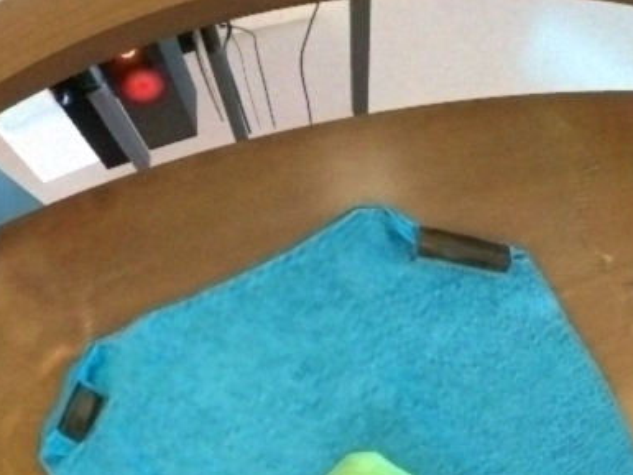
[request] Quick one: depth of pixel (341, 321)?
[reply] Roughly 19.1 cm
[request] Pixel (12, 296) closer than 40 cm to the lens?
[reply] Yep
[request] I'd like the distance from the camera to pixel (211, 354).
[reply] Roughly 18.9 cm
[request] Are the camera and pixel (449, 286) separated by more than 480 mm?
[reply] Nope
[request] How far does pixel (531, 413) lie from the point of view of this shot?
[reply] Roughly 15.9 cm
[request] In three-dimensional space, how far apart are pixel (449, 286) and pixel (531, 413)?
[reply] Roughly 7.6 cm
